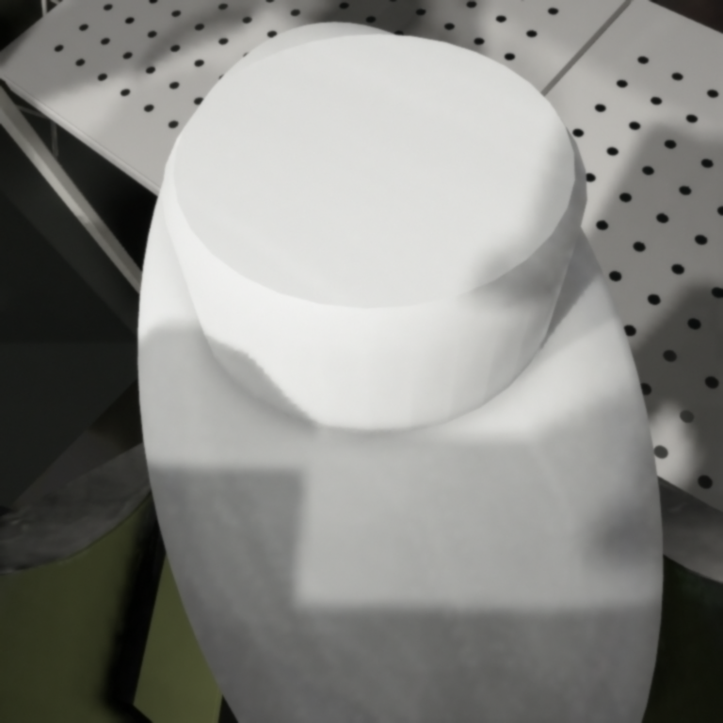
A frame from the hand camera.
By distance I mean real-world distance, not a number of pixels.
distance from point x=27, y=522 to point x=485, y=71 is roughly 6.6cm
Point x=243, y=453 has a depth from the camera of 6.6cm.
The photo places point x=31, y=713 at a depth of 5.9cm.
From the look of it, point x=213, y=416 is 6.9cm from the camera.
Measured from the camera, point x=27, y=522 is 7.8cm away.
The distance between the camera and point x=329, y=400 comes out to 6.3cm.
